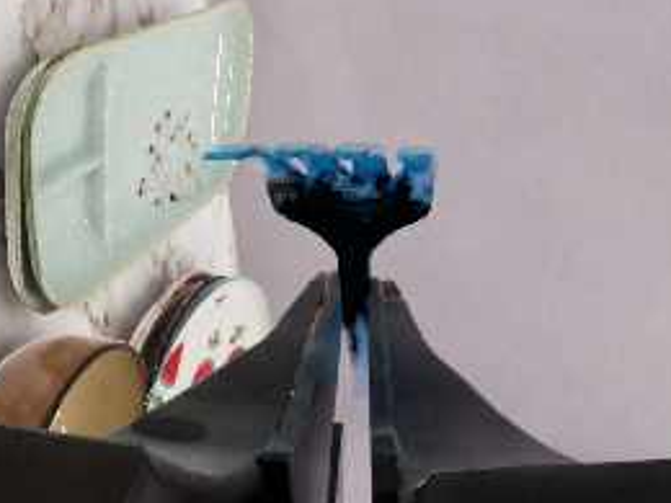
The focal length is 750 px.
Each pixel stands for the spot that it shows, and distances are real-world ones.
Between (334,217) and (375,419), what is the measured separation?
0.038m

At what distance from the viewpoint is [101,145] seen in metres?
0.366

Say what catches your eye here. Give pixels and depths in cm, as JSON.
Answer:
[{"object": "blue fork", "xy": [352, 207], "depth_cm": 11.1}, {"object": "light green rectangular plate", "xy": [83, 161], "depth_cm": 35.8}]

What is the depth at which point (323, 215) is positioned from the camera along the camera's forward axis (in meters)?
0.113

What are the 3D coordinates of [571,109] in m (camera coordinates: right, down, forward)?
(0.173, -0.102, 0.518)

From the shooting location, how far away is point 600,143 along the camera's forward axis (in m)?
0.533

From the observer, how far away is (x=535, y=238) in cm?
63.0

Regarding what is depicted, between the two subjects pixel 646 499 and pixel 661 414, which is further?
pixel 661 414

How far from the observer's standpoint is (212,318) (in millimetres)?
589

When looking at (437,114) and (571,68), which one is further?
(437,114)

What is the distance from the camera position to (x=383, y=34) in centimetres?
51.7

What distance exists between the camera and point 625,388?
0.757m

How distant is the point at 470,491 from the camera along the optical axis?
3.3 centimetres

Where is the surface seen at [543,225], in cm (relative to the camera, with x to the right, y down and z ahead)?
(17.6, -2.1, 61.5)

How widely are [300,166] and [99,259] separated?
0.284 m

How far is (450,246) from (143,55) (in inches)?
14.43

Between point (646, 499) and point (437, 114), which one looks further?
point (437, 114)

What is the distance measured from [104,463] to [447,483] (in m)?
0.016
